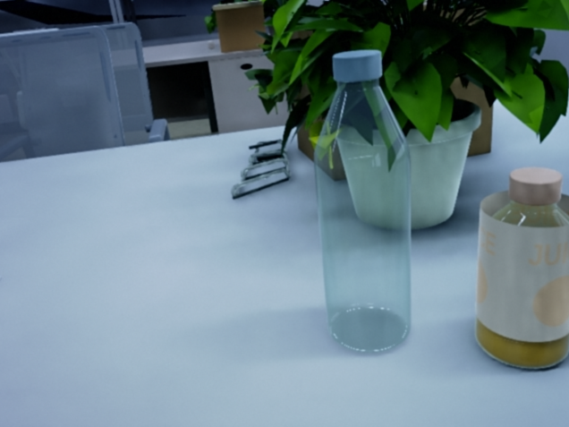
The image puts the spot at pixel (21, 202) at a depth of 82.6 cm.
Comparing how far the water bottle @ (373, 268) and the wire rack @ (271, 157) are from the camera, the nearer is the water bottle.
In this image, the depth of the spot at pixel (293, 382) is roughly 38.2 cm.
